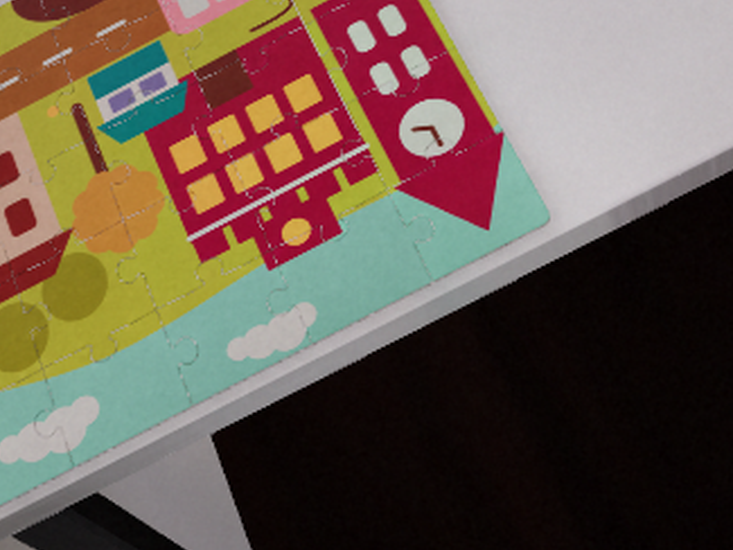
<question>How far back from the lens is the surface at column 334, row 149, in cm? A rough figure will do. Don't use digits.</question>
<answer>fifty-nine centimetres</answer>
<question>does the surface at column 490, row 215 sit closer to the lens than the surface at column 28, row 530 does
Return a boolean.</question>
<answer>true</answer>
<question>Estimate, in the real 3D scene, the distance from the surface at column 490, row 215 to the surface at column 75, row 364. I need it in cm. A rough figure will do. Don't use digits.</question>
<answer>eighteen centimetres</answer>
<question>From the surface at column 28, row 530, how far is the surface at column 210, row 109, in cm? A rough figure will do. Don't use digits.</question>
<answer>twenty-one centimetres</answer>
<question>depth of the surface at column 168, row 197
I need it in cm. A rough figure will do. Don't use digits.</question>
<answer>sixty centimetres</answer>
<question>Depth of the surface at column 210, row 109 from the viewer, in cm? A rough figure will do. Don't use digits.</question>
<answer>sixty-two centimetres</answer>
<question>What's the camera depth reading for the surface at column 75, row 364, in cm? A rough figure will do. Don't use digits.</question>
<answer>fifty-eight centimetres</answer>
